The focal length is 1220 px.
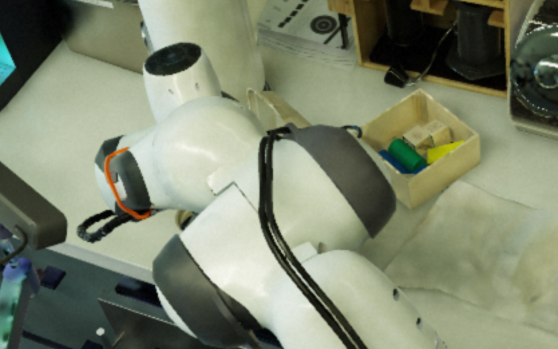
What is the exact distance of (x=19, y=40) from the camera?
6.519 feet

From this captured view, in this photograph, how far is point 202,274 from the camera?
973 mm

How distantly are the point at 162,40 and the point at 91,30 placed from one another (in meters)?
0.290

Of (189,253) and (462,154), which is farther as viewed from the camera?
(462,154)

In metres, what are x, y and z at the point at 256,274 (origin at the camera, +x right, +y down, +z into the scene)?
(-0.018, 0.080, 0.968)

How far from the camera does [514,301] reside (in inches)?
62.73

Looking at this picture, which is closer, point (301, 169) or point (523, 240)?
point (301, 169)

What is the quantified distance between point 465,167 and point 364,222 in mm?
780

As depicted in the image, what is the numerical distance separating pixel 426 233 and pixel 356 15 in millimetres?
372

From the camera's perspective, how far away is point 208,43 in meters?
1.712

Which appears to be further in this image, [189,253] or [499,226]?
[499,226]

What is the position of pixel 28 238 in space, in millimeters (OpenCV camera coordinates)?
(-215, 55, 1056)

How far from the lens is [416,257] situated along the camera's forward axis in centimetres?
166.5

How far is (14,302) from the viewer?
3.737 feet

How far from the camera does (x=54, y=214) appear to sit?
3.485 feet

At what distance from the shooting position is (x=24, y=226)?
1.056m

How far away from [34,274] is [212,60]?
0.638 m
